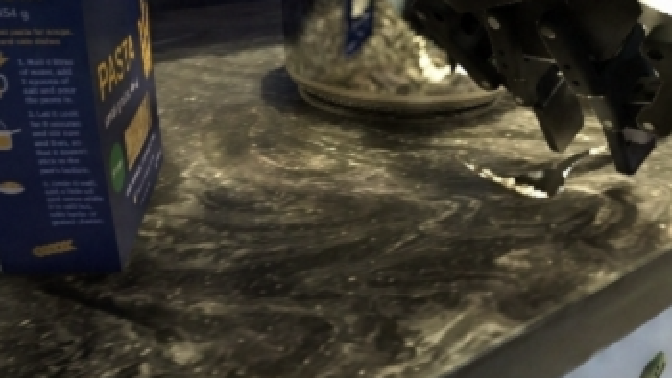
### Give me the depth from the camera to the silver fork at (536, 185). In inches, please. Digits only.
11.8

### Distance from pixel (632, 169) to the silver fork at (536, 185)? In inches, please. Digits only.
1.7

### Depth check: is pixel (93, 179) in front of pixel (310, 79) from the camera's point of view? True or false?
True

